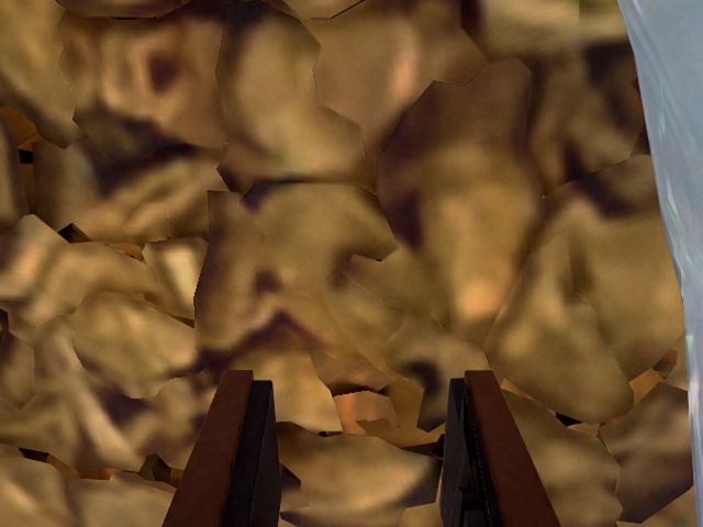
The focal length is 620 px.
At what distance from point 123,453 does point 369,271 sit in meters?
0.086

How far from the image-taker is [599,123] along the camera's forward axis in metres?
0.112

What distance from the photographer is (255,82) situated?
4.42 inches

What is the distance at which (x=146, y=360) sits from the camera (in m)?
0.134

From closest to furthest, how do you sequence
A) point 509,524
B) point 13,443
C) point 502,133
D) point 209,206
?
point 509,524 → point 502,133 → point 209,206 → point 13,443

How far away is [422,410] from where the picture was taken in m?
0.121

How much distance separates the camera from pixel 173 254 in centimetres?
12.5

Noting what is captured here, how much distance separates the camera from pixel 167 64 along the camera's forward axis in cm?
11.6

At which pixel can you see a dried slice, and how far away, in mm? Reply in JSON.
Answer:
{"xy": [354, 473], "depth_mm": 104}

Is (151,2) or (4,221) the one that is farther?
(4,221)

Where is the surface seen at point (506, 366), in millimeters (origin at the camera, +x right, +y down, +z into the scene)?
(27, 18, 108)

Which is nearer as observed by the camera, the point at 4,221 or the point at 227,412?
the point at 227,412

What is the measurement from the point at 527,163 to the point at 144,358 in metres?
0.089

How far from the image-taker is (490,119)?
8.8 centimetres

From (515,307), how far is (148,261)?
0.073 meters

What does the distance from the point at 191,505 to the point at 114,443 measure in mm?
89

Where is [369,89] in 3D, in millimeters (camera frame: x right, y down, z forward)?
(3, -30, 106)

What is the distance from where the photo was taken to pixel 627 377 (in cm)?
11.8
